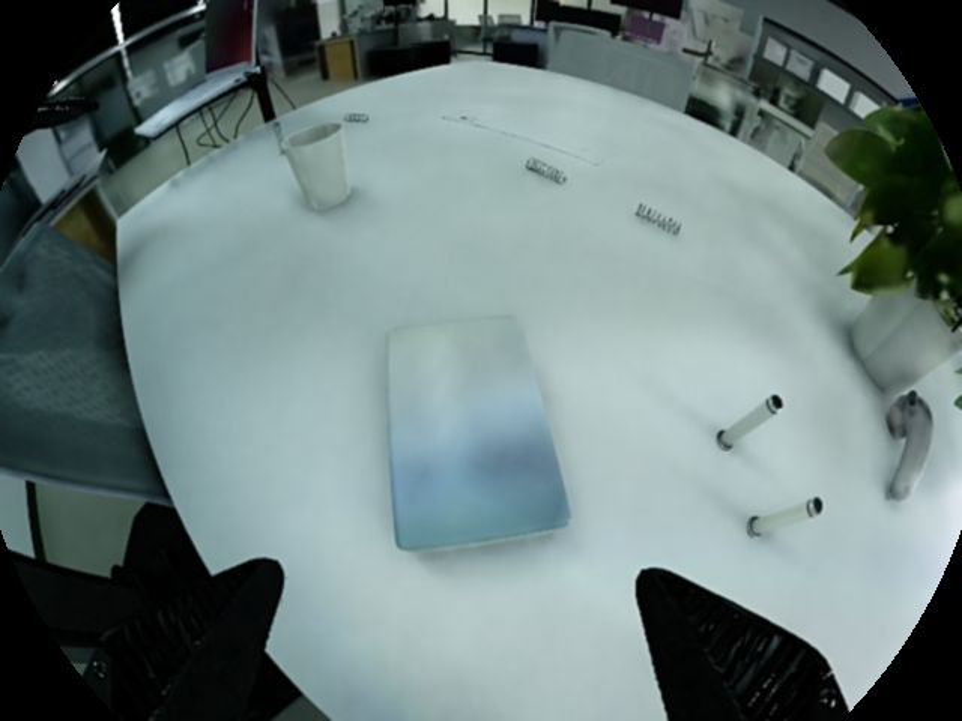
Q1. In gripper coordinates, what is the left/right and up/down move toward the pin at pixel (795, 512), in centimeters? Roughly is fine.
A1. 18 to the right, 5 down

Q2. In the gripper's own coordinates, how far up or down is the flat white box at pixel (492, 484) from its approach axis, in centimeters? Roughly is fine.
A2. 3 down

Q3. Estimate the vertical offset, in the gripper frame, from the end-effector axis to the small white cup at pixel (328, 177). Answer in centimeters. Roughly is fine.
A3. 14 up

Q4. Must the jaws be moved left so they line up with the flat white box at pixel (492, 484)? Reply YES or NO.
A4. NO

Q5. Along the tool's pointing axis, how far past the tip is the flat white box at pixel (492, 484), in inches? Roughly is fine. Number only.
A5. 2

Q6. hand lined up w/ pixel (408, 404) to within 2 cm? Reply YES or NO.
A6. NO

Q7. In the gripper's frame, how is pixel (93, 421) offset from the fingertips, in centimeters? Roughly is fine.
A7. 29 to the left, 2 down, 6 forward

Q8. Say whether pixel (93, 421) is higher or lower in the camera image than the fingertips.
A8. higher

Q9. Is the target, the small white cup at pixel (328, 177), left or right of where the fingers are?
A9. left

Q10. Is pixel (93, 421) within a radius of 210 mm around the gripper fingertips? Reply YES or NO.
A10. NO

